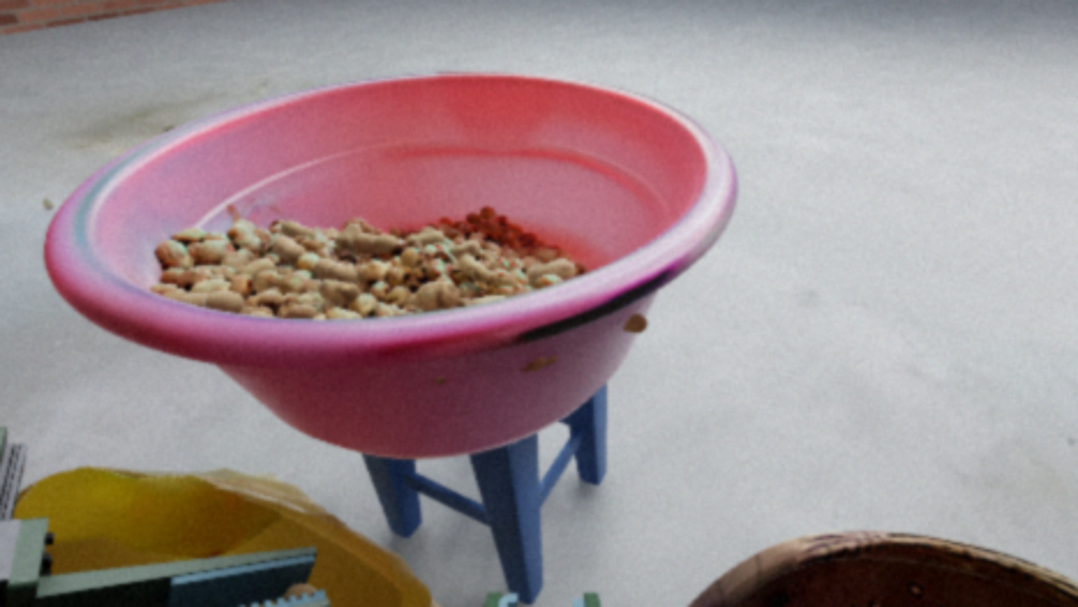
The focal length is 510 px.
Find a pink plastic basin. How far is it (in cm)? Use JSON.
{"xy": [557, 162], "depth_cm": 48.8}
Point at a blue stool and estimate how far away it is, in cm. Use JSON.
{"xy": [400, 485], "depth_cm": 53.9}
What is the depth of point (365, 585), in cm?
42.1
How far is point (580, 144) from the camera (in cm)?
47.0
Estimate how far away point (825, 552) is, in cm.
46.8
